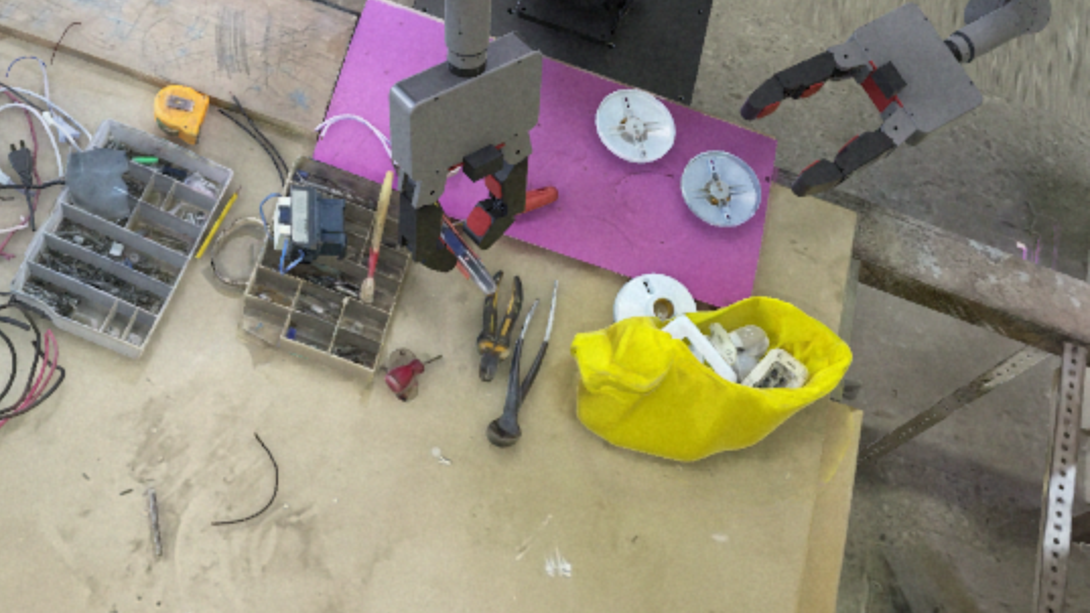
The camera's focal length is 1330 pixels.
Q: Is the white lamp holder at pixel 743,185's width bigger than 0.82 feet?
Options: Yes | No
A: No
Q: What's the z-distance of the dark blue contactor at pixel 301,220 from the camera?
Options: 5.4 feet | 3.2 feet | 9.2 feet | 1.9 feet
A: 5.4 feet
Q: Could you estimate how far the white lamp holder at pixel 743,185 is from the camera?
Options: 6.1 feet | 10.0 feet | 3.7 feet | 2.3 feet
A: 6.1 feet
